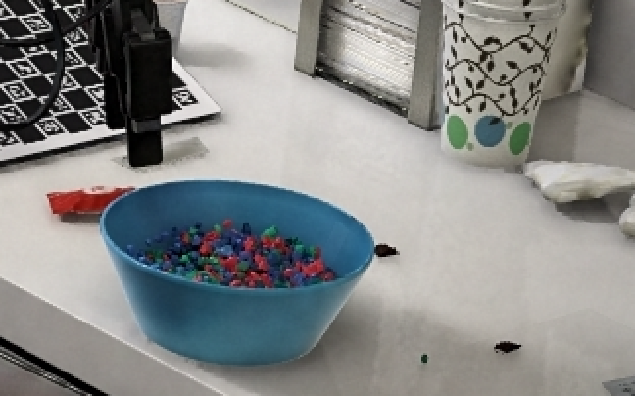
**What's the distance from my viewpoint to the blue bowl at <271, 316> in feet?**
approximately 12.4 feet

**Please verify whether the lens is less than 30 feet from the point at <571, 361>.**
yes

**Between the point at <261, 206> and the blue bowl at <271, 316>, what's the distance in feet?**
approximately 0.5 feet

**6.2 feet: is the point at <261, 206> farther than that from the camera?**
yes

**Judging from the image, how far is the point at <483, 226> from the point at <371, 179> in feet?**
approximately 0.3 feet

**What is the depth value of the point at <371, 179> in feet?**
approximately 13.5 feet

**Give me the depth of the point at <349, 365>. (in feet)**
approximately 12.6 feet

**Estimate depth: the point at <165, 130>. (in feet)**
approximately 13.7 feet

